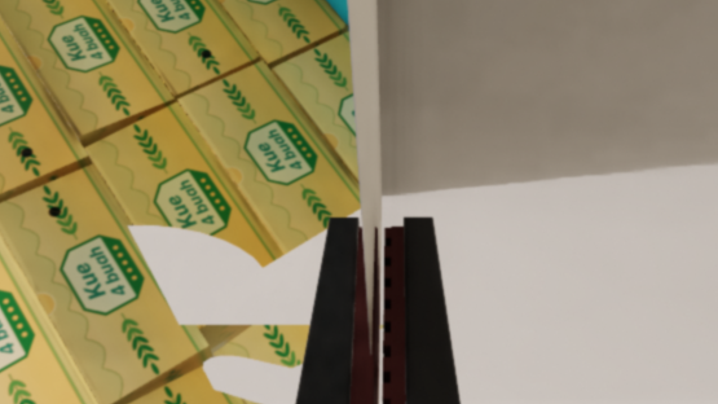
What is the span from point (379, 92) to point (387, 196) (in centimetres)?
3.5

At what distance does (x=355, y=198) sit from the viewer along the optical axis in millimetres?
487

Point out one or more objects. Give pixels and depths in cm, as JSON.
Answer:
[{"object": "yellow box", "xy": [258, 158], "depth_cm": 49.3}]

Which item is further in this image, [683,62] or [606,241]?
[606,241]

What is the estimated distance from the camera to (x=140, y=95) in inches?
20.09

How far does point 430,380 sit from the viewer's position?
9.7 cm

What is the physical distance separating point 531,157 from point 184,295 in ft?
0.365

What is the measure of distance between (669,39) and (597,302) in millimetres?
102

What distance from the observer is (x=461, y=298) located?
0.717ft

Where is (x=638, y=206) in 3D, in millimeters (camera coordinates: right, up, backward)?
(68, -1, -179)

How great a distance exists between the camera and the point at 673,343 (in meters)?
0.241

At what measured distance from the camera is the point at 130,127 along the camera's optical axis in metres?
0.498

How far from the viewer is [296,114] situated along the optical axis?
512 mm

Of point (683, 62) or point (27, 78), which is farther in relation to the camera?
point (27, 78)

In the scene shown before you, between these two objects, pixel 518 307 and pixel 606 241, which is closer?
pixel 606 241

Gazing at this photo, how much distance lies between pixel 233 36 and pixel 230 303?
35.0 cm

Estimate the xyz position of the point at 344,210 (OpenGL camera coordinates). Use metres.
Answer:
(-0.009, -0.005, -0.482)

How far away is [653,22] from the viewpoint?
0.440 feet
